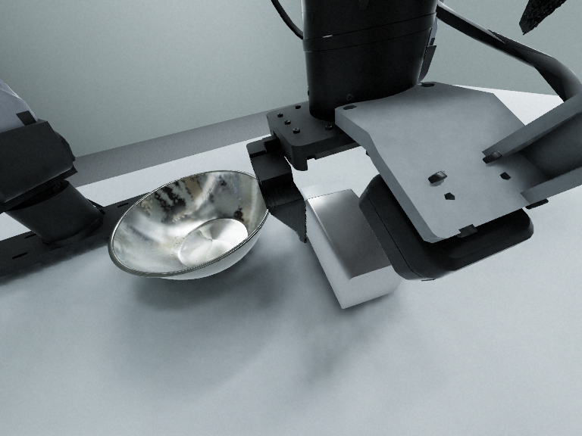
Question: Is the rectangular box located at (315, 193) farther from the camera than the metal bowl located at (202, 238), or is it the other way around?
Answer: metal bowl

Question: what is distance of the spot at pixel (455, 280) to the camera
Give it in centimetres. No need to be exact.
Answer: 19

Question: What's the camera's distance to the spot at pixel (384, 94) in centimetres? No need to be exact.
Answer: 9

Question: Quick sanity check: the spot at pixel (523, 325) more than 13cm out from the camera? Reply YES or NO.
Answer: YES

